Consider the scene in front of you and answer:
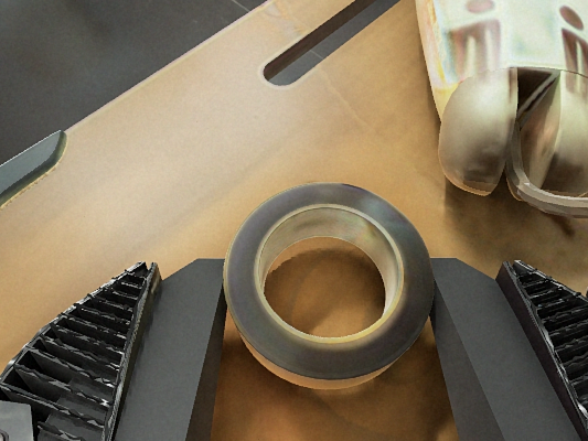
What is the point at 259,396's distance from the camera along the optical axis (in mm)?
124

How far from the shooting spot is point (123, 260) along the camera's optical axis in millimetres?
145

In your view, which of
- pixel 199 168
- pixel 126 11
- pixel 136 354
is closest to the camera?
pixel 136 354

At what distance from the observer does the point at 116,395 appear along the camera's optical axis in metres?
0.078

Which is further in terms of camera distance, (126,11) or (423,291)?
(126,11)

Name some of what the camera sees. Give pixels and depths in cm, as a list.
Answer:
- cream white cable (564, 203): 11.0 cm
- tape roll (299, 367): 10.0 cm

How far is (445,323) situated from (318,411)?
1.84 inches

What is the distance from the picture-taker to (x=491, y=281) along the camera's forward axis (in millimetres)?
110

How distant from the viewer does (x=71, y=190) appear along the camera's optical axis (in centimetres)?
15.8

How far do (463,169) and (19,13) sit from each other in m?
1.198

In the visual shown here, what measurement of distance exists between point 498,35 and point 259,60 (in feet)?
0.330

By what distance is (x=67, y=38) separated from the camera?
37.40 inches

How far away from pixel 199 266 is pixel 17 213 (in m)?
0.084

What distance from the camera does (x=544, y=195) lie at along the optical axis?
119 mm

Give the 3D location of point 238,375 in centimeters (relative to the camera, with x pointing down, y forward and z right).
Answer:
(4.7, 12.7, -1.7)

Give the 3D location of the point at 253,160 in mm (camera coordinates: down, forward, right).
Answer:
(-24, 165, -16)

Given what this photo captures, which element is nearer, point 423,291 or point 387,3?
point 423,291

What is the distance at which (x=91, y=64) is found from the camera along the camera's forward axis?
2.985 feet
